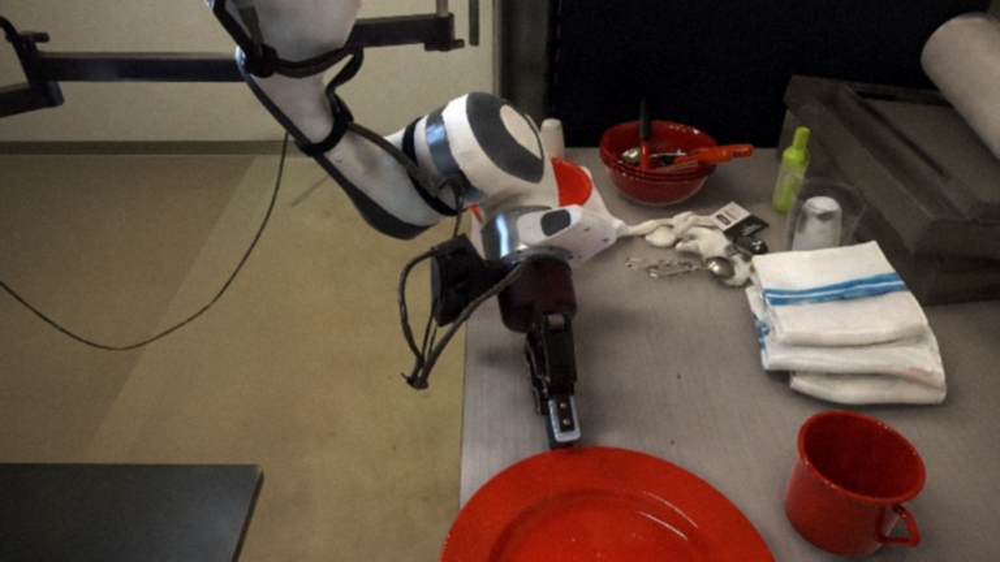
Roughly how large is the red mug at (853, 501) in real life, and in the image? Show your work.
Actual span: about 11.3 cm
Endpoints: (849, 556), (861, 413)
Span in pixels = sqrt((861 - 849)^2 + (556 - 413)^2) = 144 px
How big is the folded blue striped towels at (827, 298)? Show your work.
Actual span: about 14.7 cm
Endpoints: (763, 306), (908, 289)
Span in pixels = sqrt((908 - 763)^2 + (306 - 289)^2) = 146 px
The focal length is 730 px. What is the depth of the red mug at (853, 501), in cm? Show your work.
Depth = focal length * actual span / span in pixels = 730 * 11.3 / 144 = 57.3 cm
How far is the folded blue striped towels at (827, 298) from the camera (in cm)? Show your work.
Depth = focal length * actual span / span in pixels = 730 * 14.7 / 146 = 73.5 cm
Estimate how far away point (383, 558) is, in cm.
159.6
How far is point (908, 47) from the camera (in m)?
1.107
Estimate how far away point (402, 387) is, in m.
2.022
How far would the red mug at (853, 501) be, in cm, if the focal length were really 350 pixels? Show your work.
Depth = focal length * actual span / span in pixels = 350 * 11.3 / 144 = 27.5 cm
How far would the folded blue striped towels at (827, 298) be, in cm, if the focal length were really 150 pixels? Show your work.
Depth = focal length * actual span / span in pixels = 150 * 14.7 / 146 = 15.1 cm
